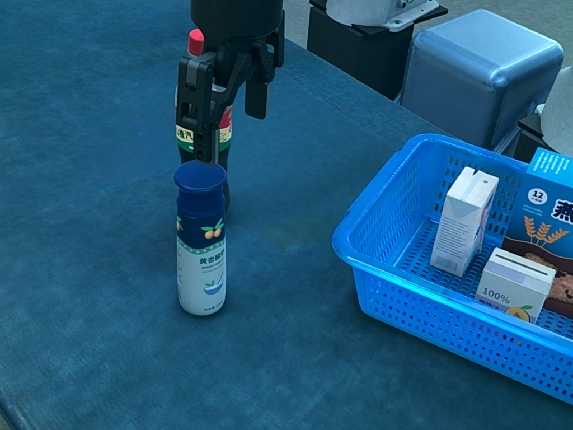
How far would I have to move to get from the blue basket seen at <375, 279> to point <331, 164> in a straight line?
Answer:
308 mm
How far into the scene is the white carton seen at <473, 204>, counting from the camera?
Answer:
811 mm
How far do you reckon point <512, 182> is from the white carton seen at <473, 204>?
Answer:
249 mm
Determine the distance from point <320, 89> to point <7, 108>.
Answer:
468 mm
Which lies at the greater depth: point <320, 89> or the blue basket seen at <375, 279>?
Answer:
point <320, 89>
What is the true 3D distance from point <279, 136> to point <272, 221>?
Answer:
188 mm
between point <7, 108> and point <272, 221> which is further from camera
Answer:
point <7, 108>
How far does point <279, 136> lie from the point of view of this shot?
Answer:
1084 mm
